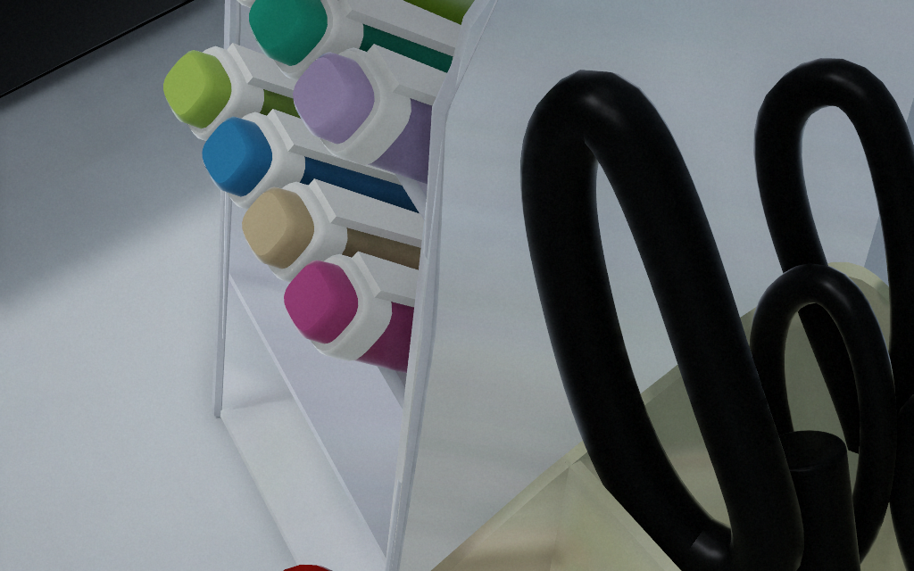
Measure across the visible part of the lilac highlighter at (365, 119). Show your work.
Real span ≈ 1.7 cm
Edges: (353, 161), (386, 49)
Span in pixels = √((386 - 353)² + (161 - 49)²) = 117 px
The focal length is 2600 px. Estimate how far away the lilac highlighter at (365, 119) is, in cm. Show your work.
Distance = focal length · real span / span in pixels = 2600 · 1.7 / 117 = 37.8 cm
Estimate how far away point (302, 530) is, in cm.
51.1
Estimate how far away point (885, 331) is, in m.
0.39
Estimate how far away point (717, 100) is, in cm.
39.5
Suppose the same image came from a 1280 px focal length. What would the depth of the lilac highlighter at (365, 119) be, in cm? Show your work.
Distance = focal length · real span / span in pixels = 1280 · 1.7 / 117 = 18.6 cm
